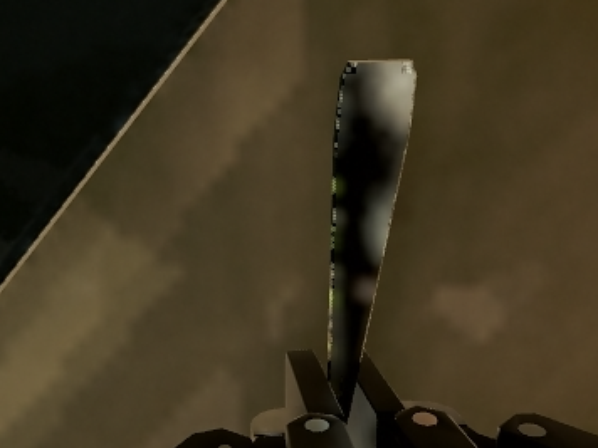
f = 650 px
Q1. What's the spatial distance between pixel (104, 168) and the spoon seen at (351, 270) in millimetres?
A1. 80

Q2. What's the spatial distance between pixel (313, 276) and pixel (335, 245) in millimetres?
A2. 64

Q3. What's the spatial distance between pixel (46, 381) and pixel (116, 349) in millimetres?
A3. 24

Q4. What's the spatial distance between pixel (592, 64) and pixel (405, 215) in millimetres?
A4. 65

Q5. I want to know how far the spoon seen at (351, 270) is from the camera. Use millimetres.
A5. 133

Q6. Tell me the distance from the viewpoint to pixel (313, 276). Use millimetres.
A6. 192

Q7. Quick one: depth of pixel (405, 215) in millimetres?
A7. 192

